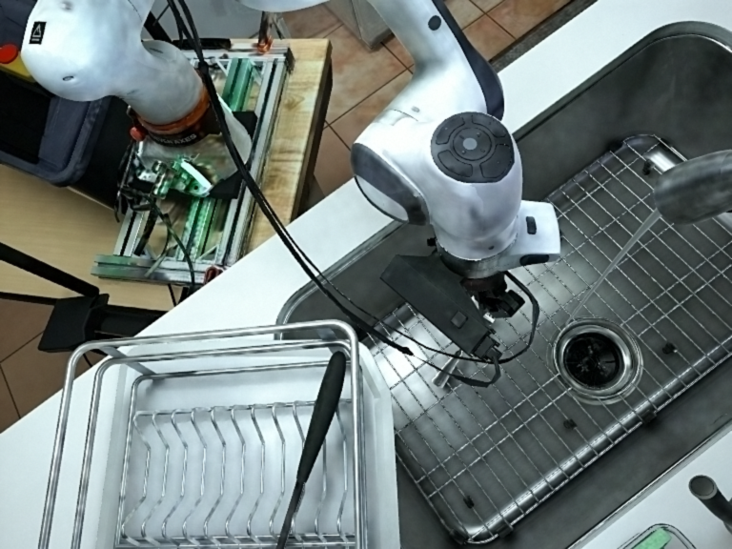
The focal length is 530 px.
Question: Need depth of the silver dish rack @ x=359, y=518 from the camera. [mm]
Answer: 462 mm

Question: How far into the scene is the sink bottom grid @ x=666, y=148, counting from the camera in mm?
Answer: 885 mm

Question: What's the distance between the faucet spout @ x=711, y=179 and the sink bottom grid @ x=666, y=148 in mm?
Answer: 631 mm

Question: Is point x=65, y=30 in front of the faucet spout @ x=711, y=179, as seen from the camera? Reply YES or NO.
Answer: NO

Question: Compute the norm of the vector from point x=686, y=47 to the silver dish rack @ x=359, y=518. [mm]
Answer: 752 mm

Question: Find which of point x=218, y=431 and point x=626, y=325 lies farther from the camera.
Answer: point x=626, y=325

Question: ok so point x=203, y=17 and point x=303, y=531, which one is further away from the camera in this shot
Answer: point x=203, y=17

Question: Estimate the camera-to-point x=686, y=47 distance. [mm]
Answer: 743 mm

